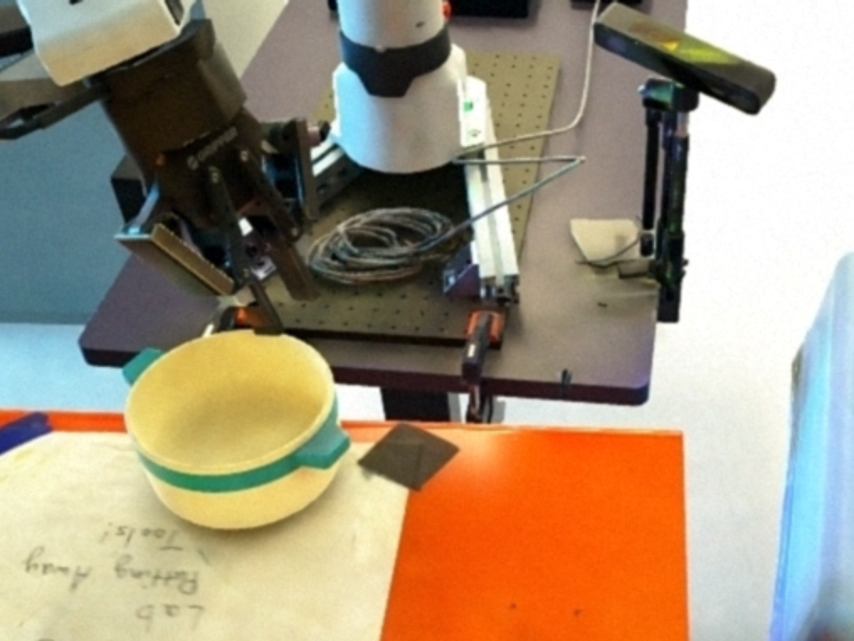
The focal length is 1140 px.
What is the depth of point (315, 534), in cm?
69.7
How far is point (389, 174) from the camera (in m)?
1.38
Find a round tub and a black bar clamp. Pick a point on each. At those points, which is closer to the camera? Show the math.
Round tub: pixel (241, 423), depth ~ 75.7 cm
Black bar clamp: pixel (473, 360), depth ~ 109.9 cm
Depths: 75.7 < 109.9
Closer: round tub
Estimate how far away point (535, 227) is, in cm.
132.1
